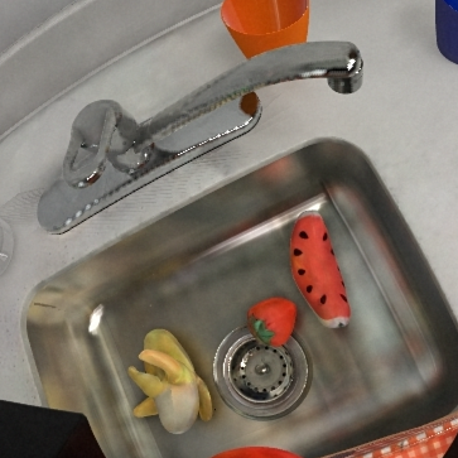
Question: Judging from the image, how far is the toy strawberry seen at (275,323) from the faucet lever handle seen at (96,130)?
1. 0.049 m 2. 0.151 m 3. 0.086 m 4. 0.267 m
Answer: 4. 0.267 m

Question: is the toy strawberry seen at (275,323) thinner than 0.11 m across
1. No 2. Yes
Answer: 2. Yes

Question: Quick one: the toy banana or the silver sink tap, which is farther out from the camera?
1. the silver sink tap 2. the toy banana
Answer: 2. the toy banana

